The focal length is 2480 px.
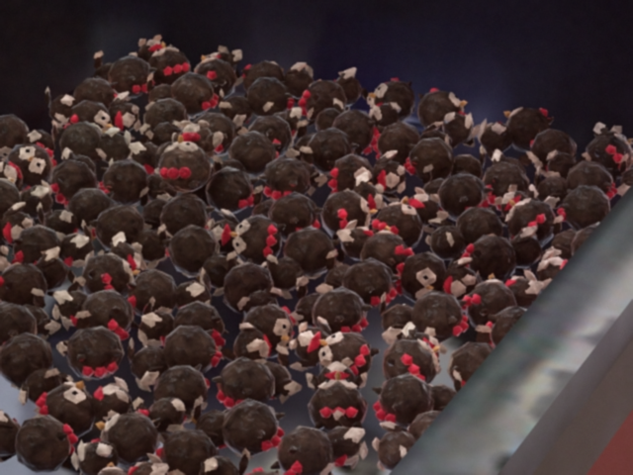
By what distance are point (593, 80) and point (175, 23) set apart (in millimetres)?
233

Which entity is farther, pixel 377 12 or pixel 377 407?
pixel 377 12

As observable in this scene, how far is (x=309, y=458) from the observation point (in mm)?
947

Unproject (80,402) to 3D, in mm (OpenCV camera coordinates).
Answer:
(-93, 65, 979)

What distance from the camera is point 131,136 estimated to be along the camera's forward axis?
1.236 metres

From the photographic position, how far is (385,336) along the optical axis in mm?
1045

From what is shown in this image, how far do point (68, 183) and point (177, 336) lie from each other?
168 millimetres

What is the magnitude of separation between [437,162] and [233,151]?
3.84 inches

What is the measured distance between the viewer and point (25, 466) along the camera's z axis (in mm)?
973

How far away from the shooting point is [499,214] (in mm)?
1165

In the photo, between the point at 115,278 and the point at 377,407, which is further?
the point at 115,278

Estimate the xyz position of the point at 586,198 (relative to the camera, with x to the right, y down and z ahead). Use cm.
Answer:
(12.3, -1.8, 112.7)

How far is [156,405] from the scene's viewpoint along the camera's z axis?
98.1 cm

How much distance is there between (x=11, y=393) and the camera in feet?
3.353

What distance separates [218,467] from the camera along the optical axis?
3.085 feet

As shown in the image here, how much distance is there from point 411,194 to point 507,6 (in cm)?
11.0

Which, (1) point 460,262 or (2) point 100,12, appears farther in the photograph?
(2) point 100,12
